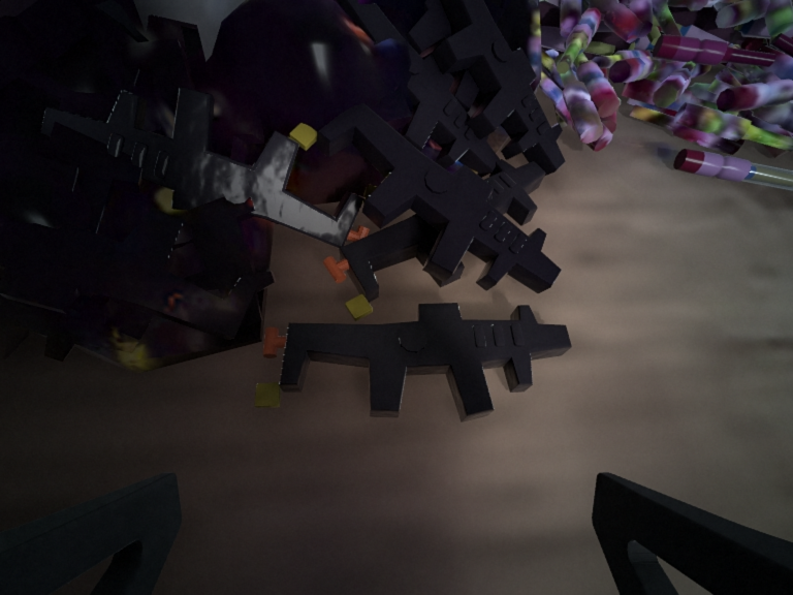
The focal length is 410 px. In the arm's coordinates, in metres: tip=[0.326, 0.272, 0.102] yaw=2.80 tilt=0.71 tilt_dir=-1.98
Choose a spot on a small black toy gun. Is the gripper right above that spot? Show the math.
Small black toy gun: pixel (452, 346)
Where the gripper would land: (382, 501)
Error right in the image ~ 0.024 m
Error up in the image ~ 0.049 m
Image right, in the arm's axes = (cos(yaw), sin(yaw)) = (cos(2.80), sin(2.80)) = (-0.942, 0.335)
Image up, in the arm's axes = (-sin(yaw), cos(yaw)) = (-0.335, -0.942)
Move = error right * image right + error up * image up = 0.024 * (-0.942, 0.335) + 0.049 * (-0.335, -0.942) = (-0.039, -0.038) m
New position = tip + move = (0.326, 0.272) + (-0.039, -0.038) = (0.287, 0.234) m
Distance to move = sqrt((-0.039)**2 + (-0.038)**2) = 0.054 m
Lined up (within 0.02 m)? 0.054 >= 0.02, so no
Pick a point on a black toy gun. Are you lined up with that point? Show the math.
Black toy gun: pixel (461, 231)
Where the gripper would land: (382, 501)
Error right in the image ~ 0.027 m
Error up in the image ~ 0.088 m
Image right, in the arm's axes = (cos(yaw), sin(yaw)) = (cos(2.80), sin(2.80)) = (-0.942, 0.335)
Image up, in the arm's axes = (-sin(yaw), cos(yaw)) = (-0.335, -0.942)
Move = error right * image right + error up * image up = 0.027 * (-0.942, 0.335) + 0.088 * (-0.335, -0.942) = (-0.055, -0.074) m
New position = tip + move = (0.326, 0.272) + (-0.055, -0.074) = (0.271, 0.198) m
Distance to move = sqrt((-0.055)**2 + (-0.074)**2) = 0.092 m
Lined up (within 0.02 m)? 0.092 >= 0.02, so no
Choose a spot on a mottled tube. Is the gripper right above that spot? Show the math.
Mottled tube: pixel (574, 101)
Where the gripper would land: (382, 501)
Error right in the image ~ 0.088 m
Error up in the image ~ 0.170 m
Image right, in the arm's axes = (cos(yaw), sin(yaw)) = (cos(2.80), sin(2.80)) = (-0.942, 0.335)
Image up, in the arm's axes = (-sin(yaw), cos(yaw)) = (-0.335, -0.942)
Move = error right * image right + error up * image up = 0.088 * (-0.942, 0.335) + 0.170 * (-0.335, -0.942) = (-0.140, -0.131) m
New position = tip + move = (0.326, 0.272) + (-0.140, -0.131) = (0.186, 0.141) m
Distance to move = sqrt((-0.140)**2 + (-0.131)**2) = 0.192 m
Lined up (within 0.02 m)? 0.192 >= 0.02, so no
